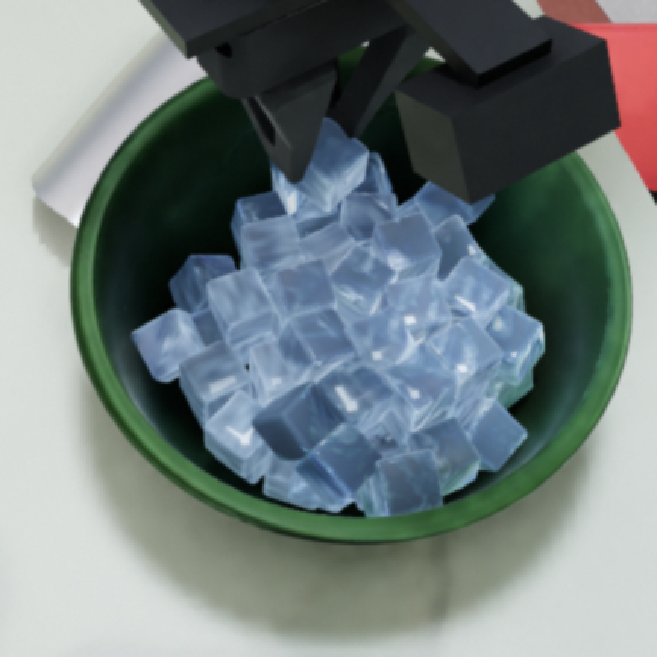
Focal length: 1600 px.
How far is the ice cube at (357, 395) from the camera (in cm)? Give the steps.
Actual size ≈ 2.2 cm
Opposite edges: (338, 366), (376, 423)
Size in the image = √((376 − 338)² + (423 − 366)²) = 69 px
Distance from the camera = focal length × actual size / size in the image = 1600 × 2.2 / 69 = 51.0 cm
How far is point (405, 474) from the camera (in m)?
0.484
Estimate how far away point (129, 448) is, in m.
0.537
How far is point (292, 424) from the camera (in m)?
0.490
